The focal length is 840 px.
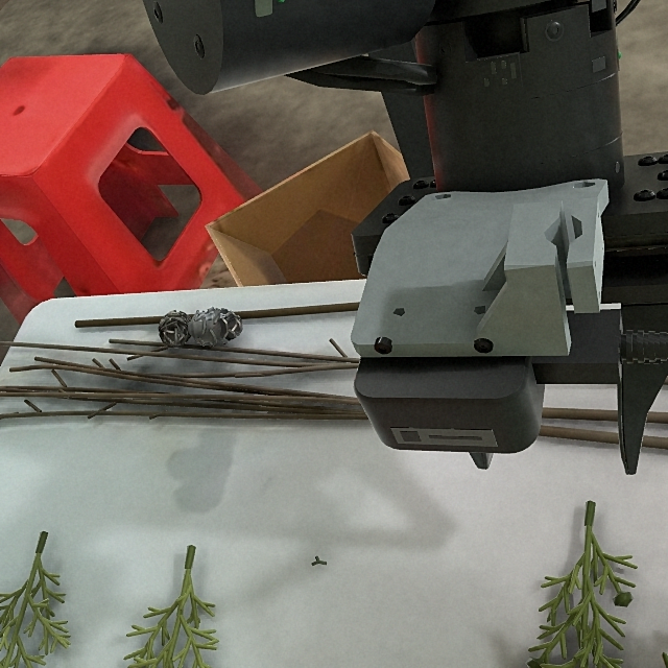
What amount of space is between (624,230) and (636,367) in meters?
0.046

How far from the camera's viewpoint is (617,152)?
9.61 inches

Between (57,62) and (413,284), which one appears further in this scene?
(57,62)

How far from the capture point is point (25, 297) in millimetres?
1492

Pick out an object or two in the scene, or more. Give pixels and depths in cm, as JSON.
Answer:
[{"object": "bare brown branch", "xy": [331, 399], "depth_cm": 42.1}, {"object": "grey ball", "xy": [214, 325], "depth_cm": 46.8}]

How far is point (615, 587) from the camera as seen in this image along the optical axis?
329 millimetres

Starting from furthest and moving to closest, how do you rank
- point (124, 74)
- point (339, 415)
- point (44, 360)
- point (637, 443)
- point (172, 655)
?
point (124, 74) → point (44, 360) → point (339, 415) → point (172, 655) → point (637, 443)

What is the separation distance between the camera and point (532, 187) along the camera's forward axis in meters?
0.236

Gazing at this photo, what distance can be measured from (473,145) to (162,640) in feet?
0.862

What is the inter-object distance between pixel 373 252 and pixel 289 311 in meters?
0.219

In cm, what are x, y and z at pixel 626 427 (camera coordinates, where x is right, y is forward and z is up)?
(9.5, 27.2, -3.0)

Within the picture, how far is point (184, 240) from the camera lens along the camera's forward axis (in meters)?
1.476

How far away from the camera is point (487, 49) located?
0.235 meters

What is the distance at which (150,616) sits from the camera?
0.378 meters

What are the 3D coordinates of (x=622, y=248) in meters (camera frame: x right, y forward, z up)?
(0.081, 0.236, 0.024)

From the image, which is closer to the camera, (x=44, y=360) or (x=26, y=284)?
(x=44, y=360)

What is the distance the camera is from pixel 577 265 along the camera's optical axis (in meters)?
0.164

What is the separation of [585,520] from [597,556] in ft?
0.052
